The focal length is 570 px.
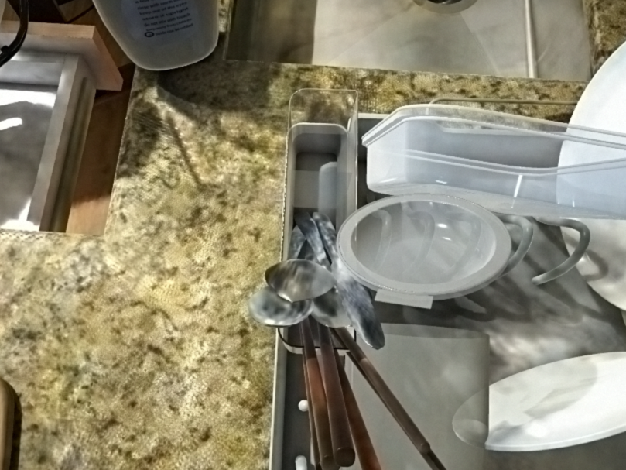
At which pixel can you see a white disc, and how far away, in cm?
(516, 423), 38.1 cm

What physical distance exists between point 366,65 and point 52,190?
1.425 feet

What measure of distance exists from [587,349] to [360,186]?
237 mm

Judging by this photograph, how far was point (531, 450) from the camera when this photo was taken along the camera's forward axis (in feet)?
1.129

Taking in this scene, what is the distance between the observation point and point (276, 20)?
31.01 inches

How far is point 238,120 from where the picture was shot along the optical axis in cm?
56.9

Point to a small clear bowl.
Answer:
(449, 258)

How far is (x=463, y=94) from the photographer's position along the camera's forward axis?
585 mm

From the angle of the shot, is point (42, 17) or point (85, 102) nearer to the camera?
point (85, 102)

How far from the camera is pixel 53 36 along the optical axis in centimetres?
64.0

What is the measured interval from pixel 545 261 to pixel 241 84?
33.9 cm

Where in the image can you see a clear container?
(407, 159)

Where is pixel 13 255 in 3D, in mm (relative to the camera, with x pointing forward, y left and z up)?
(523, 281, -19)

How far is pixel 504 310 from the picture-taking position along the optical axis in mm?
503

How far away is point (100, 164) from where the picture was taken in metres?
1.461

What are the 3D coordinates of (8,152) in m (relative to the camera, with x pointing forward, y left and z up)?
(0.687, 0.378, 0.103)

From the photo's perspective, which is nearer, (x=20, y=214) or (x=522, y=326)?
(x=522, y=326)

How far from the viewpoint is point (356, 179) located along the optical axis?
387 mm

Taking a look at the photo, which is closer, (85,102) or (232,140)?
(232,140)

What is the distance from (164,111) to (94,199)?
3.138 ft
